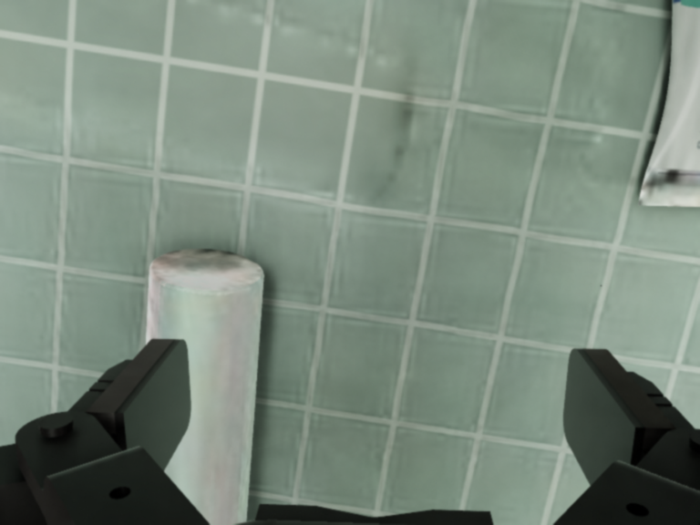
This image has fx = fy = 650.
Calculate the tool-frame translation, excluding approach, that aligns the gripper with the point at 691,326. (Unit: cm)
13.3 to the right, 3.3 down
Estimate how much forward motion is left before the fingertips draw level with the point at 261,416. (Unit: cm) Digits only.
12.2
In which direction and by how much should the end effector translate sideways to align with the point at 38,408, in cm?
15.3 to the left
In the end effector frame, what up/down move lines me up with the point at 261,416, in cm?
7.8 down
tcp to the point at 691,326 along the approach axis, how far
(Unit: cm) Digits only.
12.4
